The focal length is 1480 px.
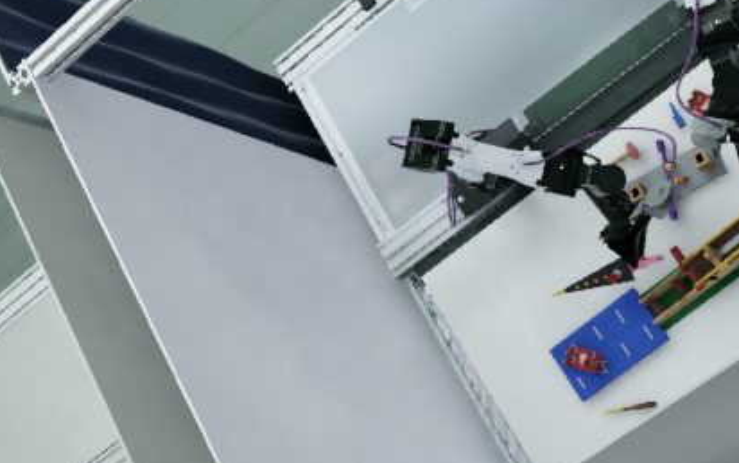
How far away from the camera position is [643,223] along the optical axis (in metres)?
2.71

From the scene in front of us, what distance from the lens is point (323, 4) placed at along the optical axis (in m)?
4.30

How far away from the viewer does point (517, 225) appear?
3073mm

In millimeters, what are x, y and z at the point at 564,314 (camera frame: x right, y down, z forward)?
(393, 168, 2996)

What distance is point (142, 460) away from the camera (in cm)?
225.5

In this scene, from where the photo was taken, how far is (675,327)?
2881mm

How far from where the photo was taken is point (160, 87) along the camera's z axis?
300.7 cm

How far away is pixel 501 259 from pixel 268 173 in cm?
51.6

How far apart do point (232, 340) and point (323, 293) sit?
1.451 feet

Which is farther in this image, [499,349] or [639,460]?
[499,349]

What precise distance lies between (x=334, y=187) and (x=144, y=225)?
0.87 metres

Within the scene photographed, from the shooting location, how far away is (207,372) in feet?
7.51

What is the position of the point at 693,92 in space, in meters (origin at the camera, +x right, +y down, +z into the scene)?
(0.632, -0.271, 2.911)

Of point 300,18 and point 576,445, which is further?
point 300,18

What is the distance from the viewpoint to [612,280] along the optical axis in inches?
109.79

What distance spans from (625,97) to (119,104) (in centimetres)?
102.4
